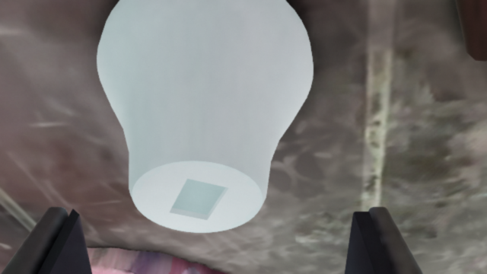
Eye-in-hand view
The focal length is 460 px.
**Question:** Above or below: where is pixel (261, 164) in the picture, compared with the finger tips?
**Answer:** above

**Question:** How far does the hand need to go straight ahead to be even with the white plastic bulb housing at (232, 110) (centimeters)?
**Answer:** ~1.4 centimeters

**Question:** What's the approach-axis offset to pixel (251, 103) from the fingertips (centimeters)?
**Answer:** ~1.7 centimeters

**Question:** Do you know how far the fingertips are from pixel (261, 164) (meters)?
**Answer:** ~0.020 meters

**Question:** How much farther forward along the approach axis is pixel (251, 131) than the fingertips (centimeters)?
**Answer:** ~1.2 centimeters

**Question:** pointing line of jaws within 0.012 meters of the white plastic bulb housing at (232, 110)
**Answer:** no

